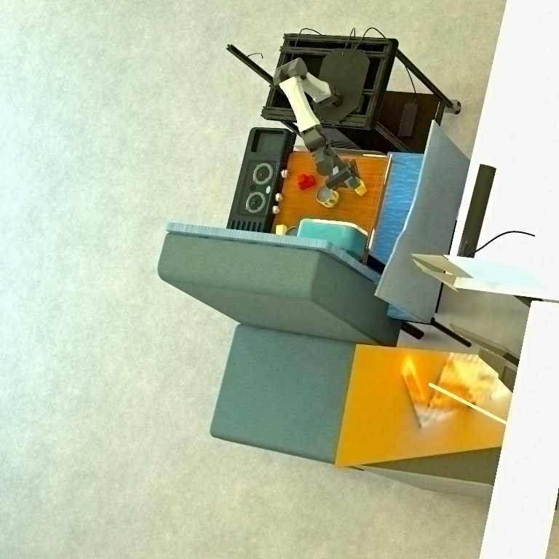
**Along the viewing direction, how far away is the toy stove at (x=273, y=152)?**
approximately 4.81 metres

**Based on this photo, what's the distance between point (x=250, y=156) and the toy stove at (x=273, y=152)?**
approximately 0.09 metres

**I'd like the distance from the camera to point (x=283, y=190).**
approximately 4.75 metres

